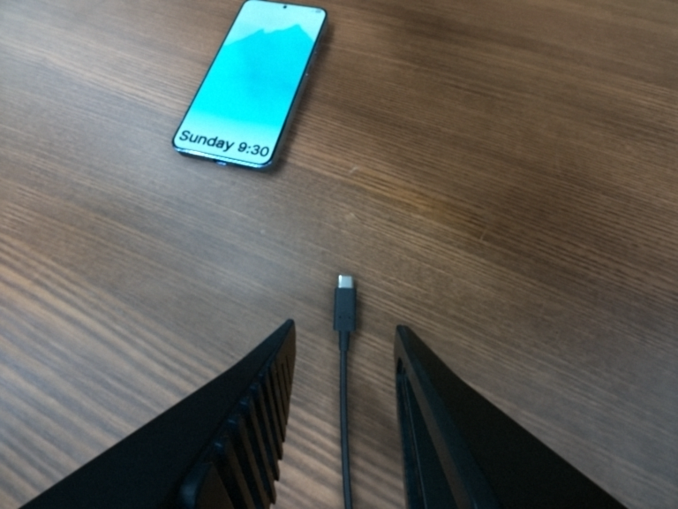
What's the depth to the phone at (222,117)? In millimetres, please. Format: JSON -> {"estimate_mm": 170}
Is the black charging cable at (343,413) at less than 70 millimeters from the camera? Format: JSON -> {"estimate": false}
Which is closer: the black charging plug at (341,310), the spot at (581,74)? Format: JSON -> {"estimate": "black charging plug at (341,310)"}
